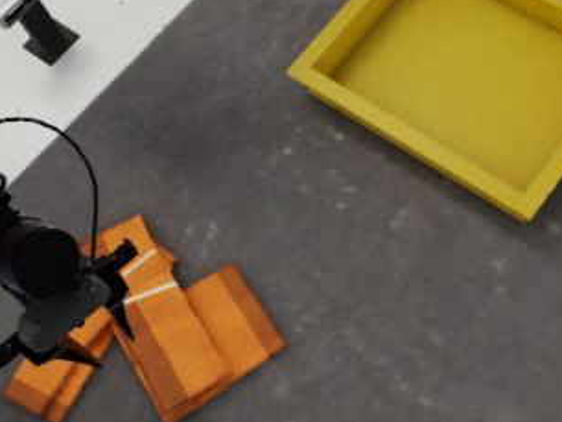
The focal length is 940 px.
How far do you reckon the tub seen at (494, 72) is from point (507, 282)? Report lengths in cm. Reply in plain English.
Estimated: 28.0 centimeters.
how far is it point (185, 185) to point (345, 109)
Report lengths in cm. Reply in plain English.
My estimate is 22.7 centimeters.
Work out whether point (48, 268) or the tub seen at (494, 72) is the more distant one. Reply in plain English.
The farther one is the tub seen at (494, 72).
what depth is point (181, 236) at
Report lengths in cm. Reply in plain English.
The depth is 117.0 centimeters.
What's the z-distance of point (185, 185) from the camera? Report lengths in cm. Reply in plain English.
I'd say 120.0 centimeters.
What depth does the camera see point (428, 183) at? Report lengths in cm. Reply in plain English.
113.1 centimeters from the camera.
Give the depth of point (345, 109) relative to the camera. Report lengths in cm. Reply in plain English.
I'd estimate 113.7 centimeters.
